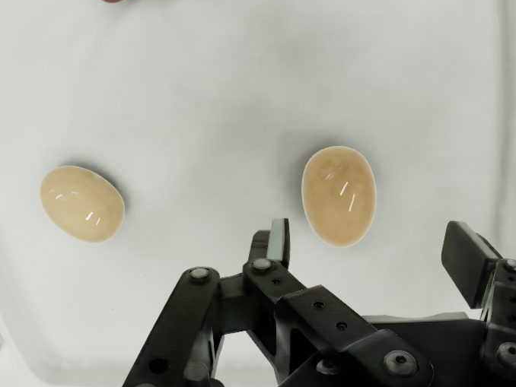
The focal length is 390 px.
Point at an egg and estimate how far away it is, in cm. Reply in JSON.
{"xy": [345, 195], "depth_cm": 20.6}
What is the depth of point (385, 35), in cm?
21.2
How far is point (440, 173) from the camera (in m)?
0.245
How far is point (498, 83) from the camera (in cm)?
21.9
